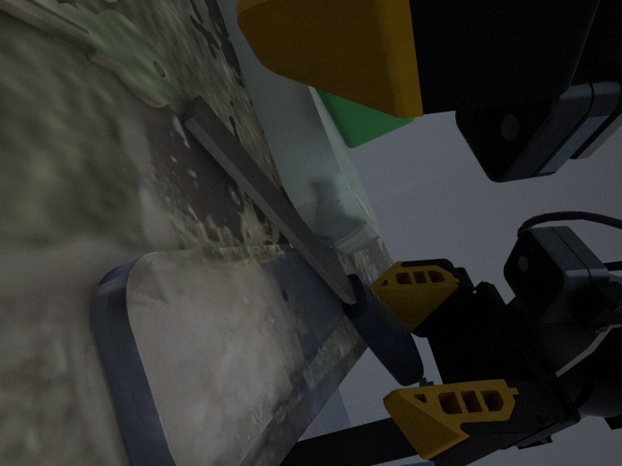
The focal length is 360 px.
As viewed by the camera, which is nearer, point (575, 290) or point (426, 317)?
point (575, 290)

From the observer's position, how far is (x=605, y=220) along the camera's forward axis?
240mm

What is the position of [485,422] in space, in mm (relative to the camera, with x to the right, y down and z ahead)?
(86, 93, 177)

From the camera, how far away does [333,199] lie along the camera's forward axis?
0.201 metres

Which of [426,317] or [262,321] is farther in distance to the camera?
[426,317]

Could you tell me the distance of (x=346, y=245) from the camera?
0.279 metres

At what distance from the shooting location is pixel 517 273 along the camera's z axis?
21.4 centimetres

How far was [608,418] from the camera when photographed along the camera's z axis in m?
0.281

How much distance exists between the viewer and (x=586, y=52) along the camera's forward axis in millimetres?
78

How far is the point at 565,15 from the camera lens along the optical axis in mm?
62

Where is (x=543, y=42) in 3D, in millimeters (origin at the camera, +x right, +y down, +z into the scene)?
(43, -35, 66)

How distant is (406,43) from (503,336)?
0.216 m

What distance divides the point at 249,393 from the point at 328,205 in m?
0.138

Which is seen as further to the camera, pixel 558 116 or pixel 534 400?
pixel 534 400

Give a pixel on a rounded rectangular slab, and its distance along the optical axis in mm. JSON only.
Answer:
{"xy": [199, 355], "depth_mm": 66}

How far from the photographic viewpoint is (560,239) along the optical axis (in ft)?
0.628

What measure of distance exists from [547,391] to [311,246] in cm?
15.4

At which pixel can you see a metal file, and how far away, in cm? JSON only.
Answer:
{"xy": [370, 307], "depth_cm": 18.3}
